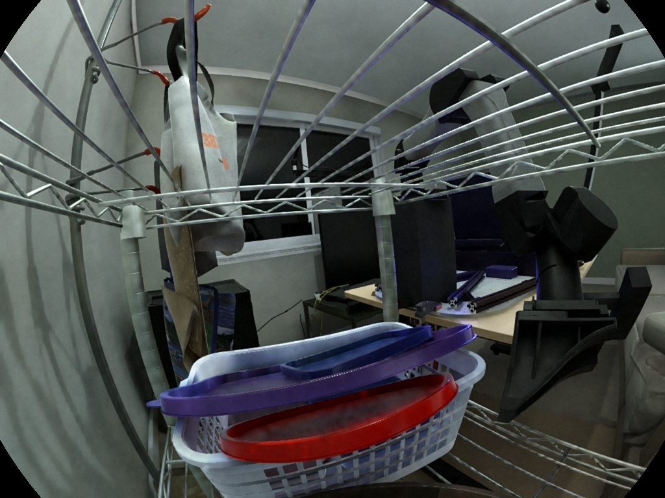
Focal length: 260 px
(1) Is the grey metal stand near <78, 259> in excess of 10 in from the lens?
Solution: yes
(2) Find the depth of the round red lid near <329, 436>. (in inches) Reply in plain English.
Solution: I'd say 4 in.
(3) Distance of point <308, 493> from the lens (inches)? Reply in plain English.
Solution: Its depth is about 6 in.
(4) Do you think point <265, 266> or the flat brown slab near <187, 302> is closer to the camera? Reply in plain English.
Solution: The flat brown slab near <187, 302> is nearer the lens.
